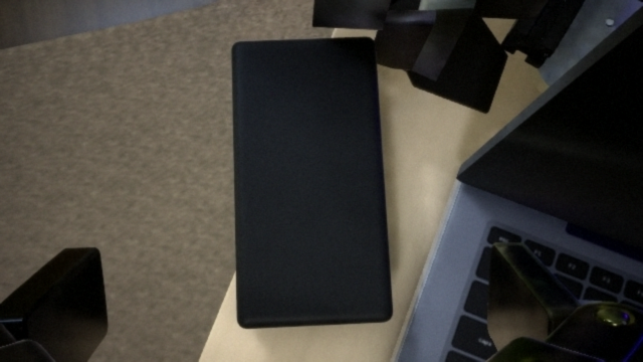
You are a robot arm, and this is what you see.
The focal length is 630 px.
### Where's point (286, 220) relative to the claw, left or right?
left

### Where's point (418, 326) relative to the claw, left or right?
right

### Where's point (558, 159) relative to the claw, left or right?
right

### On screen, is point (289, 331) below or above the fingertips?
below

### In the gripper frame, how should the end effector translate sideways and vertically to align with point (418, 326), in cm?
right by 5.5 centimetres and down by 9.2 centimetres

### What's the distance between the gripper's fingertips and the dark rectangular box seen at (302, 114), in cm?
about 16.9 centimetres

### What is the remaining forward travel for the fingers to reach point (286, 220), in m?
about 0.146 metres

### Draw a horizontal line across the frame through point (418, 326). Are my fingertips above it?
yes

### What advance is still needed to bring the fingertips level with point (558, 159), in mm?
about 104 millimetres

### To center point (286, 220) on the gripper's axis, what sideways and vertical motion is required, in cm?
left by 1.1 centimetres and down by 3.4 centimetres

